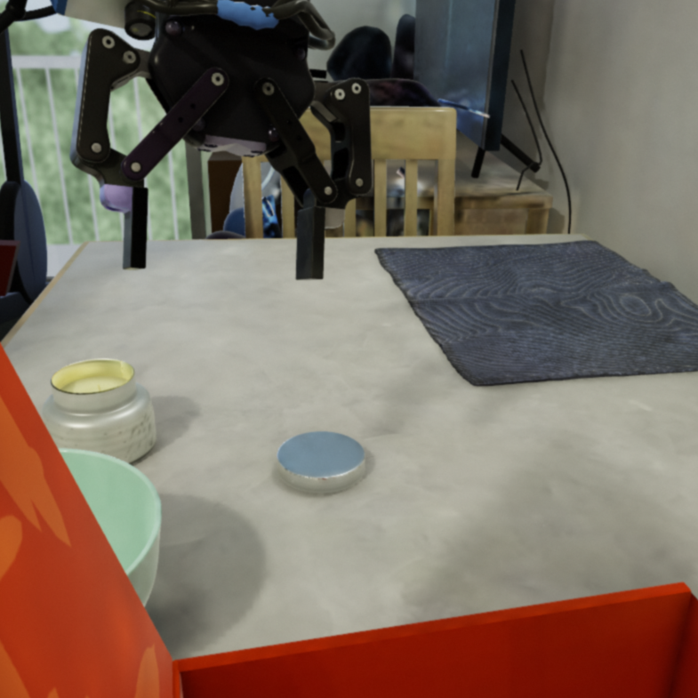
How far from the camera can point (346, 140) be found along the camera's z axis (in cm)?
39.3

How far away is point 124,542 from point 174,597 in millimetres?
42

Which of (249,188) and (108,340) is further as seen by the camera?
(249,188)

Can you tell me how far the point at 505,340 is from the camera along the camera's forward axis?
76.0cm

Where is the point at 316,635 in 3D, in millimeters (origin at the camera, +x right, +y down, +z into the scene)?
(-17, 153, 398)

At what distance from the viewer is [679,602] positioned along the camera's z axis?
0.292 m

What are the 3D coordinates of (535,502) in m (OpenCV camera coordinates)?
(0.127, 0.105, 0.512)

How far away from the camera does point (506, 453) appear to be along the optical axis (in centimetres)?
56.8

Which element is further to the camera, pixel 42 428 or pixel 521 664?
pixel 521 664

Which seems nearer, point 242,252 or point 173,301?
point 173,301

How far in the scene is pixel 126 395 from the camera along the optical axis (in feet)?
1.763

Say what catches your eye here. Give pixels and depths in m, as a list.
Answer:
- dark blue placemat (602, 292): 0.888 m
- silver lid (315, 464): 0.525 m
- wooden chair (420, 124): 1.432 m

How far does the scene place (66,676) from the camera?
167 millimetres

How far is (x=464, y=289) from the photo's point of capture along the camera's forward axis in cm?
90.1

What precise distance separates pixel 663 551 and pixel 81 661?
0.392m

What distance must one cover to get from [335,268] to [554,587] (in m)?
0.608

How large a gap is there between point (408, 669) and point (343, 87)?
0.903 ft

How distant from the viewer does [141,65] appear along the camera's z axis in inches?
13.66
